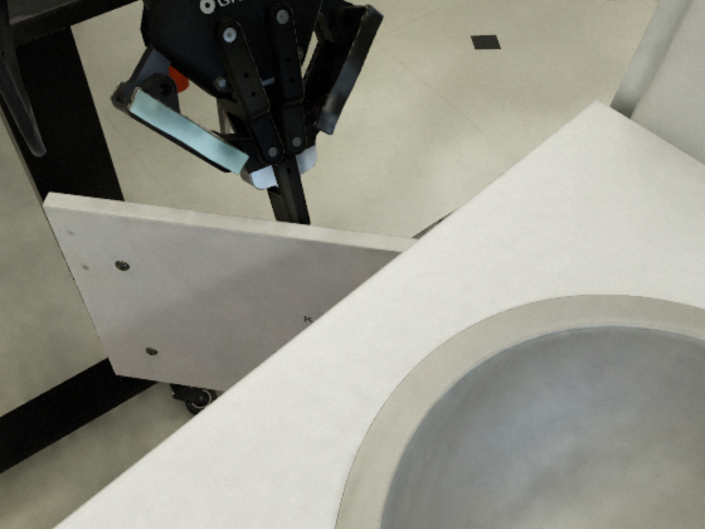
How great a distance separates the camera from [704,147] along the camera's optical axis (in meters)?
0.260

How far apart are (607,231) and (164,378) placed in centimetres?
33.6

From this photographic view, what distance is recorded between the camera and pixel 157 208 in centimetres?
35.3

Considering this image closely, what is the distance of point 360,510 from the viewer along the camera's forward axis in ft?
0.603

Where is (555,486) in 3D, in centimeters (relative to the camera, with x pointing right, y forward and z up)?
(6.3, 24.2, -6.9)

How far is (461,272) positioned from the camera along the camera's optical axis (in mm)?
227

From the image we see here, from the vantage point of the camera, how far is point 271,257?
362mm

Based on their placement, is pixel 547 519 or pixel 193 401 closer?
pixel 547 519

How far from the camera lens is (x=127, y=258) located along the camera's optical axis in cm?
37.9

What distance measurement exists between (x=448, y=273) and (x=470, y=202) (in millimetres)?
30

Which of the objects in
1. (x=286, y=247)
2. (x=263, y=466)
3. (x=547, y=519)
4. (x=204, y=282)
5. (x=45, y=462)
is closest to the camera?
(x=263, y=466)

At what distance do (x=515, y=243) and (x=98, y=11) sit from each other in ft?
1.373

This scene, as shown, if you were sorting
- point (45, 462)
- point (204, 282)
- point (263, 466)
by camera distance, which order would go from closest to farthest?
1. point (263, 466)
2. point (204, 282)
3. point (45, 462)

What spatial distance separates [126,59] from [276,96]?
1.403 meters

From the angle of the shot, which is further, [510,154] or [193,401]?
[510,154]

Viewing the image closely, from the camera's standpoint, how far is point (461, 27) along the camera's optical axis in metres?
1.718

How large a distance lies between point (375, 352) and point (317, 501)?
0.045 m

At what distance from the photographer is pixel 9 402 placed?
113.3cm

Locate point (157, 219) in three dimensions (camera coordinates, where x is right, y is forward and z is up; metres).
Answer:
(-0.093, 0.349, 0.021)

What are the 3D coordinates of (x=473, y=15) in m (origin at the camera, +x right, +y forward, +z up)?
(0.279, 1.744, 0.577)

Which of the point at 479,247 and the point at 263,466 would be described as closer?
the point at 263,466

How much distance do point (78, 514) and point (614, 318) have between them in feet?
0.507

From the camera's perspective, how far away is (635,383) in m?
0.235
